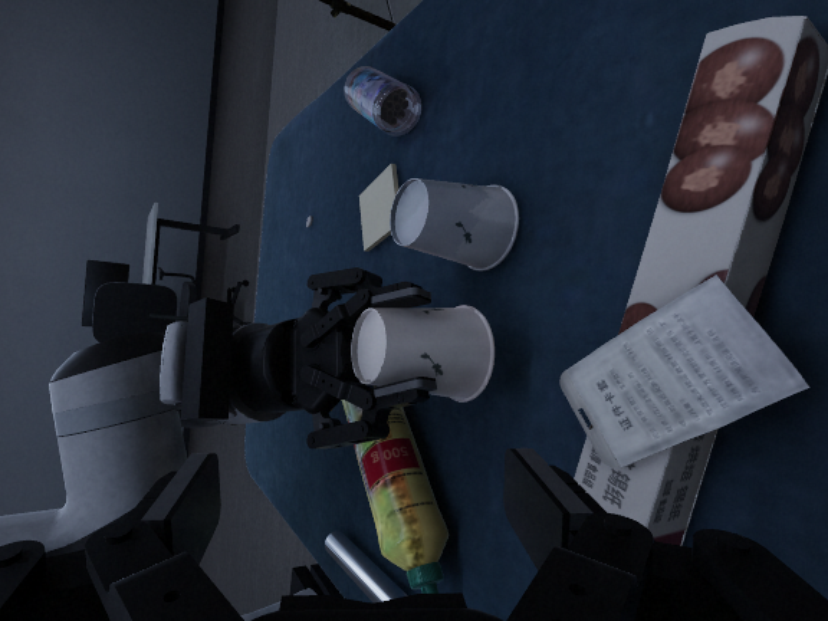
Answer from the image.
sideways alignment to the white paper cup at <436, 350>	2.2 in right.
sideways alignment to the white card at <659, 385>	5.8 in right.
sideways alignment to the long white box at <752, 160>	6.8 in right.
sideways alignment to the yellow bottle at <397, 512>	1.5 in right.
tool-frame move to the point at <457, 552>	3.6 in right, 7.6 in down and 9.4 in forward.
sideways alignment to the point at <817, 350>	8.2 in right.
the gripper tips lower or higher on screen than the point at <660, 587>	Higher.
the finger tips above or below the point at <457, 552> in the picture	Above.
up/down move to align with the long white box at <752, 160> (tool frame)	4.2 in up.
